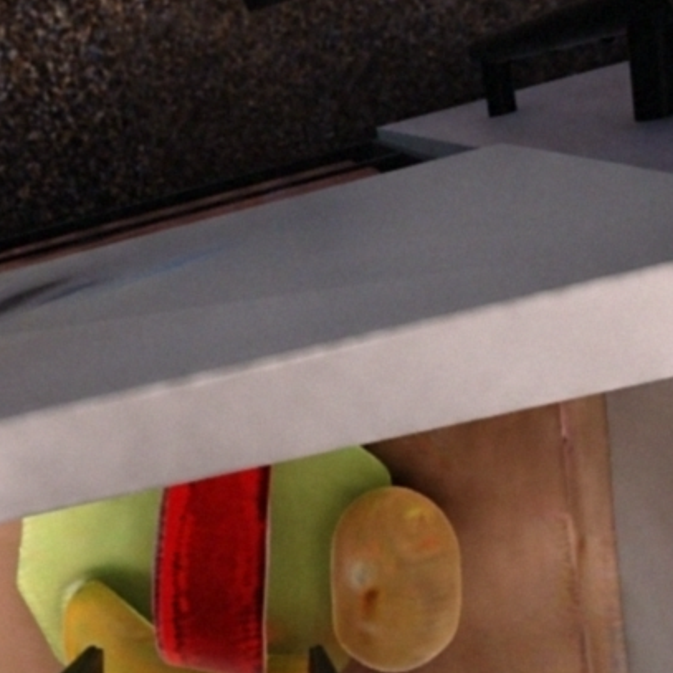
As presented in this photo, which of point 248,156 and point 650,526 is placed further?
point 248,156

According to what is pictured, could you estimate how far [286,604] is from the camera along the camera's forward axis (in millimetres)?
178

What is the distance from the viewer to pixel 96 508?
160mm

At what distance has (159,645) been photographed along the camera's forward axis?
13.8cm

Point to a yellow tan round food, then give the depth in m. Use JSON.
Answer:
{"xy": [414, 551], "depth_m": 0.146}

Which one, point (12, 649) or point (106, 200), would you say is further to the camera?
point (106, 200)

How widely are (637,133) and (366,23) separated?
408mm

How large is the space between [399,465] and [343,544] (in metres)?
0.026

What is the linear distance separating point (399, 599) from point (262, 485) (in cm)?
3.7

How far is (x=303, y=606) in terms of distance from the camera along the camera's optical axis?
7.01 inches

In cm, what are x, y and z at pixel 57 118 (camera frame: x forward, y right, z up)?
(55.2, -22.5, 17.5)

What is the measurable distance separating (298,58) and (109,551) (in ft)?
1.540

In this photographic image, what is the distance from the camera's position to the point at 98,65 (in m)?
0.542

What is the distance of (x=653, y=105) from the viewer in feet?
0.664

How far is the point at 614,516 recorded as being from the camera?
16.5cm

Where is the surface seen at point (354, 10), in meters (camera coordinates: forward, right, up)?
(0.544, 0.012, 0.247)

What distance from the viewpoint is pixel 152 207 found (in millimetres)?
558
